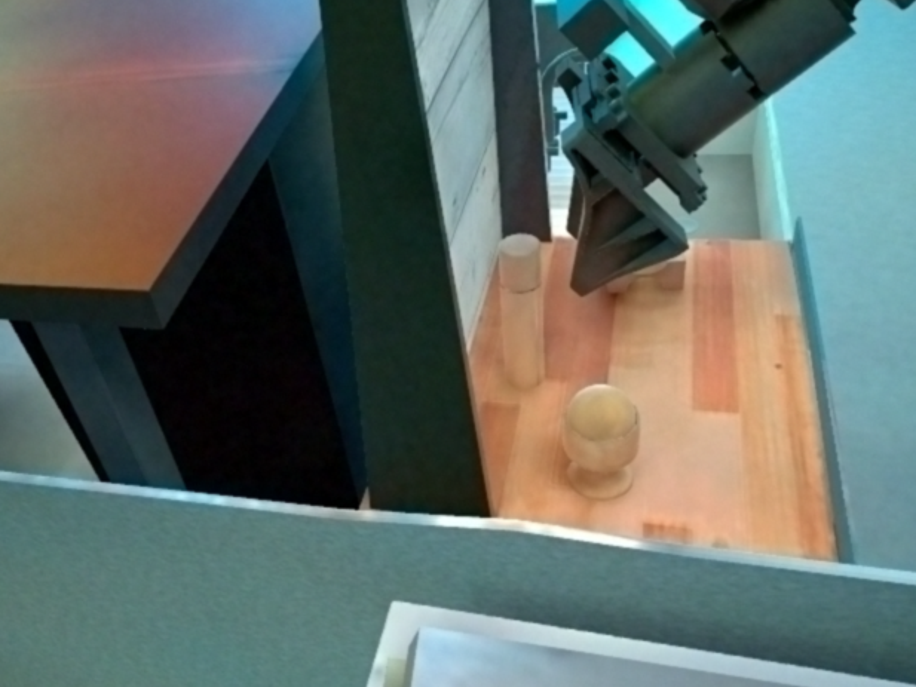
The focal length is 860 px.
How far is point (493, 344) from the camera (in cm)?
69.8
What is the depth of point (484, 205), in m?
0.717
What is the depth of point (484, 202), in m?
0.717
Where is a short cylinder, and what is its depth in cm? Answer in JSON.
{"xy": [514, 251], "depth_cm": 58.2}
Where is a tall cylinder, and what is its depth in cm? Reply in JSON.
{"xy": [515, 313], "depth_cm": 60.7}
